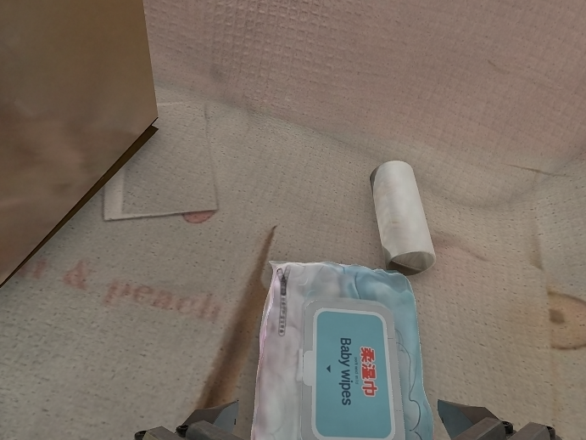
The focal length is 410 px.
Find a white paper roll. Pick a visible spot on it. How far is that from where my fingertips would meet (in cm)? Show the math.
Where the fingertips would meet: pixel (336, 398), depth ≈ 22.3 cm
White paper roll: pixel (406, 206), depth ≈ 34.6 cm
Forward = object depth - fingertip depth = 34.6 - 22.3 = 12.3 cm
Right of the fingertips ≈ 6.3 cm
Down from the fingertips ≈ -11.6 cm
Straight-line distance = sqrt(forward^2 + right^2 + down^2) = sqrt(12.3^2 + 6.3^2 + (-11.6)^2) = 18.0 cm
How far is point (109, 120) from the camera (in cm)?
31.0
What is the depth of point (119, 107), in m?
0.314
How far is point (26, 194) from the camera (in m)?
0.262
